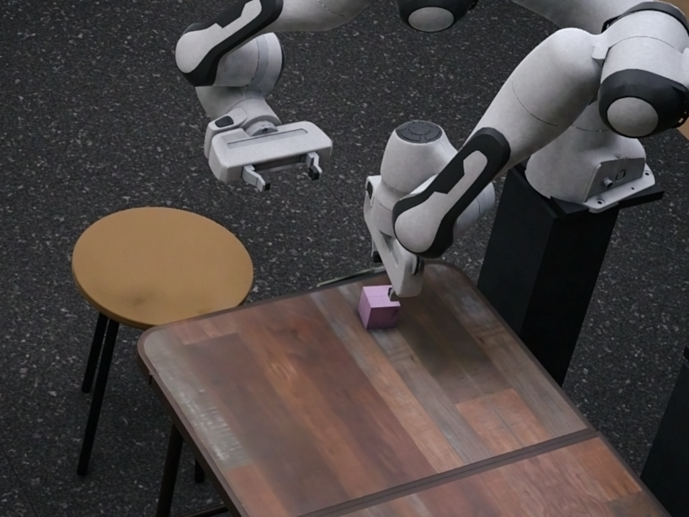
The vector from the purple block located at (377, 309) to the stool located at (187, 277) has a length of 1.8 feet.
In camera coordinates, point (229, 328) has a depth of 9.7 feet.
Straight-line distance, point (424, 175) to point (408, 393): 1.2 feet.
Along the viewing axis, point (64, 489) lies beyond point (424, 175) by 2.5 feet.
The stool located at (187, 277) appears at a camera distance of 11.2 feet.
